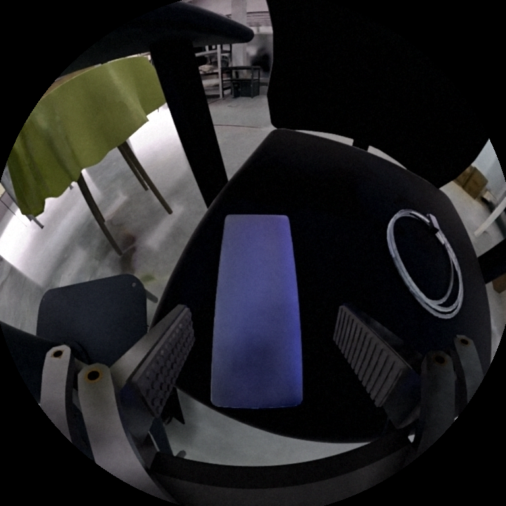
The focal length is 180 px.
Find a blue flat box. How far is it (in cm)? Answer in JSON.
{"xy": [243, 300], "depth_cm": 11.7}
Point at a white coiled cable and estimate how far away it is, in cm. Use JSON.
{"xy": [450, 253], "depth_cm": 15.0}
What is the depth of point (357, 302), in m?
0.131
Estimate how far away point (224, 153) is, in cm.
113.5
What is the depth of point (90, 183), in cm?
107.4
